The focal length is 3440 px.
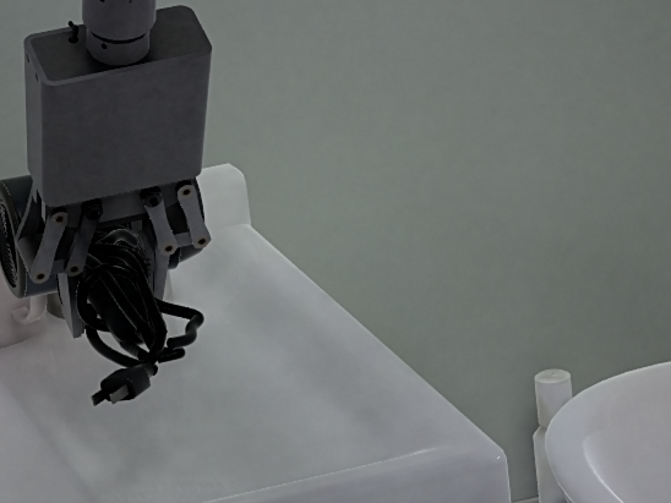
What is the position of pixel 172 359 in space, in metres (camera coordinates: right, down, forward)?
(-0.091, 0.060, 1.916)

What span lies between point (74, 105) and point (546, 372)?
0.79 metres

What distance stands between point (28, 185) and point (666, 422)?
522 mm

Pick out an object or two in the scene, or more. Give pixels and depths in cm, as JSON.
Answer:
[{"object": "black cord", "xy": [97, 326], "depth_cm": 197.7}]

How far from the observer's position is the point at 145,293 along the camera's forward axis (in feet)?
6.41

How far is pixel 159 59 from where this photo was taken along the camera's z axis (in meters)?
1.87

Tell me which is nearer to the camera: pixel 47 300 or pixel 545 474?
pixel 47 300

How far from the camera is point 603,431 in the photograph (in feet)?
7.43

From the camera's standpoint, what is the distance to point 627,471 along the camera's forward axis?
2.29 meters

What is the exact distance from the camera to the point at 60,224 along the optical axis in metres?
1.93

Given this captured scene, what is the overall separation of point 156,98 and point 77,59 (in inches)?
1.96

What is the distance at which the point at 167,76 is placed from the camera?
6.144 ft

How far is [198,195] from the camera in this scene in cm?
208.7

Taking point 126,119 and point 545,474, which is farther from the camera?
point 545,474

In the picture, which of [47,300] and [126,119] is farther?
[47,300]

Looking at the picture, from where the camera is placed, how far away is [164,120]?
1.90 metres

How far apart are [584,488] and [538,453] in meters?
0.46

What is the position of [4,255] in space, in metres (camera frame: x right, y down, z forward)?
(-0.202, 0.002, 2.101)
